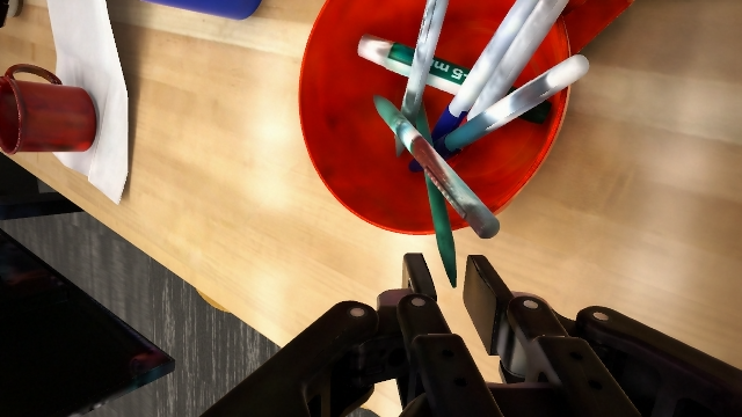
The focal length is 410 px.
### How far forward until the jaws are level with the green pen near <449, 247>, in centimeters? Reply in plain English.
Along the gripper's pointing direction, the green pen near <449, 247> lies ahead of the fingertips by 0.7 cm.

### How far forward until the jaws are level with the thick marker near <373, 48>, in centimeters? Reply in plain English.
Along the gripper's pointing direction, the thick marker near <373, 48> lies ahead of the fingertips by 9.8 cm.

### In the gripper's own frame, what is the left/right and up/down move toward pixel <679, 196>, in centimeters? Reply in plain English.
Aligning the claw with pixel <679, 196> in the gripper's frame takes 12.9 cm to the right and 2.0 cm up.

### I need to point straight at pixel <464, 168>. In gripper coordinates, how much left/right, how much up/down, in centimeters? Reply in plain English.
The in-plane displacement from the gripper axis to pixel <464, 168> amounts to 3.4 cm to the right and 2.1 cm up.

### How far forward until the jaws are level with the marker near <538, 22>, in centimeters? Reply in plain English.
Along the gripper's pointing direction, the marker near <538, 22> lies ahead of the fingertips by 1.3 cm.

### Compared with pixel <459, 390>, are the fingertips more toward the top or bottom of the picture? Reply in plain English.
The fingertips are closer to the top edge than pixel <459, 390>.

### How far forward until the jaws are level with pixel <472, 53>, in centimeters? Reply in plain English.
Along the gripper's pointing direction, pixel <472, 53> lies ahead of the fingertips by 11.7 cm.

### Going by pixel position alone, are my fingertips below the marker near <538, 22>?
Yes.

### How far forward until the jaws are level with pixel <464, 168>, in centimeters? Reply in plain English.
Along the gripper's pointing direction, pixel <464, 168> lies ahead of the fingertips by 10.6 cm.

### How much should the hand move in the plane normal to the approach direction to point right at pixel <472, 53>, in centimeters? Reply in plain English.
To center pixel <472, 53> on the tool axis, the gripper moves 3.7 cm to the right and 9.1 cm up.

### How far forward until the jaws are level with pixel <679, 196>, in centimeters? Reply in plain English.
Along the gripper's pointing direction, pixel <679, 196> lies ahead of the fingertips by 4.3 cm.

